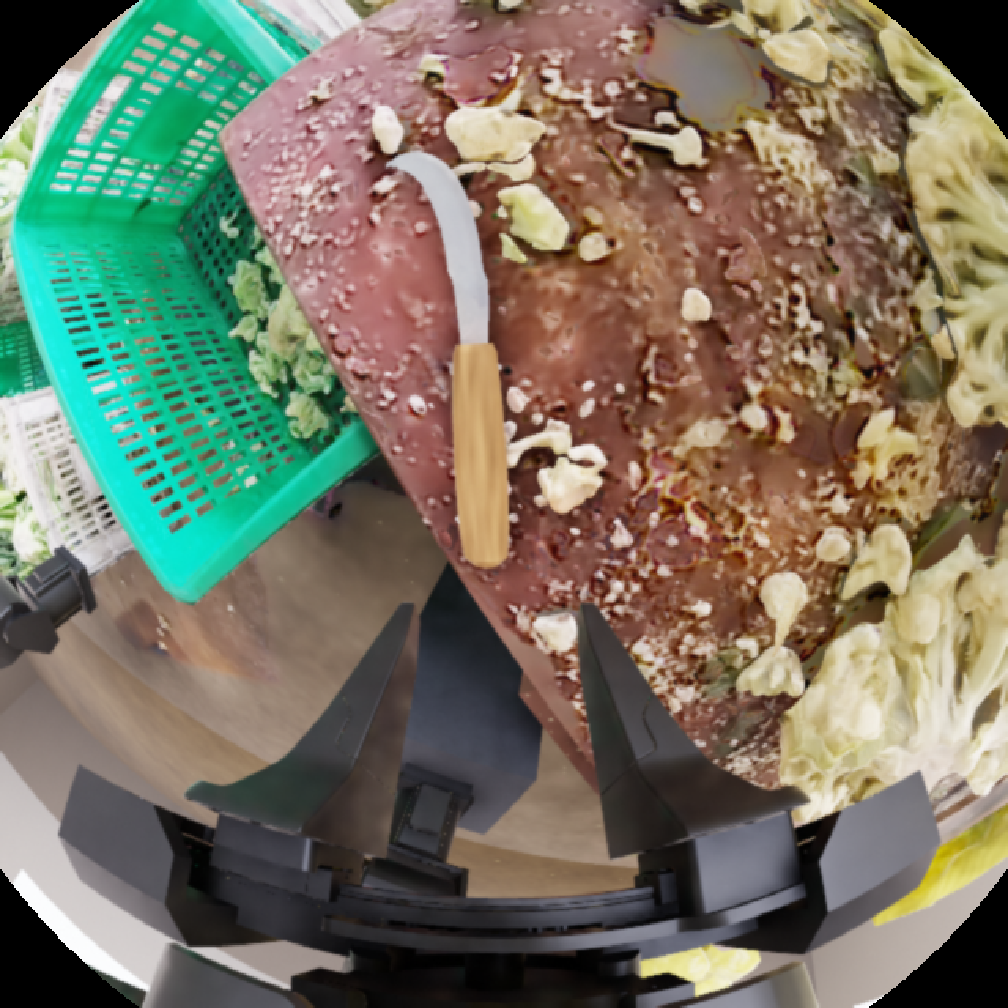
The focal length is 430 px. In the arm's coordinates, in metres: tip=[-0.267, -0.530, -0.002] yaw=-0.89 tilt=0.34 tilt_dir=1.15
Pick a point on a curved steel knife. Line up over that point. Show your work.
Curved steel knife: at (485, 435)
Where the gripper would land: (527, 507)
Error right in the image ≈ -0.015 m
Error up in the image ≈ 0.037 m
Image right, in the arm's axes = (cos(yaw), sin(yaw)) = (cos(-0.89), sin(-0.89)) = (0.629, -0.777)
Image up, in the arm's axes = (-sin(yaw), cos(yaw)) = (0.777, 0.629)
Move = error right × image right + error up × image up = -0.015 × (0.629, -0.777) + 0.037 × (0.777, 0.629) = (0.019, 0.035) m
New position = tip + move = (-0.267, -0.530) + (0.019, 0.035) = (-0.248, -0.495) m
Distance to move = √(0.019² + 0.035²) = 0.040 m
Lined up before moving (within 0.02 m)? 0.040 ≥ 0.02, so no
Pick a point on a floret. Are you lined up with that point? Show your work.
Floret: at (474, 142)
Where the gripper would land: (527, 507)
Error right in the image ≈ -0.019 m
Error up in the image ≈ 0.153 m
Image right, in the arm's axes = (cos(yaw), sin(yaw)) = (cos(-0.89), sin(-0.89)) = (0.629, -0.777)
Image up, in the arm's axes = (-sin(yaw), cos(yaw)) = (0.777, 0.629)
Move = error right × image right + error up × image up = -0.019 × (0.629, -0.777) + 0.153 × (0.777, 0.629) = (0.107, 0.111) m
New position = tip + move = (-0.267, -0.530) + (0.107, 0.111) = (-0.160, -0.419) m
Distance to move = √(0.107² + 0.111²) = 0.154 m
Lined up (within 0.02 m)? 0.154 ≥ 0.02, so no
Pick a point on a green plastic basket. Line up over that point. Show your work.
Green plastic basket: at (210, 548)
Where the gripper would land: (527, 507)
Error right in the image ≈ -0.306 m
Error up in the image ≈ -0.096 m
Image right, in the arm's axes = (cos(yaw), sin(yaw)) = (cos(-0.89), sin(-0.89)) = (0.629, -0.777)
Image up, in the arm's axes = (-sin(yaw), cos(yaw)) = (0.777, 0.629)
Move = error right × image right + error up × image up = -0.306 × (0.629, -0.777) + (-0.096) × (0.777, 0.629) = (-0.267, 0.177) m
New position = tip + move = (-0.267, -0.530) + (-0.267, 0.177) = (-0.534, -0.353) m
Distance to move = √((-0.267)² + 0.177²) = 0.320 m
Lined up before moving (within 0.02 m)? 0.320 ≥ 0.02, so no
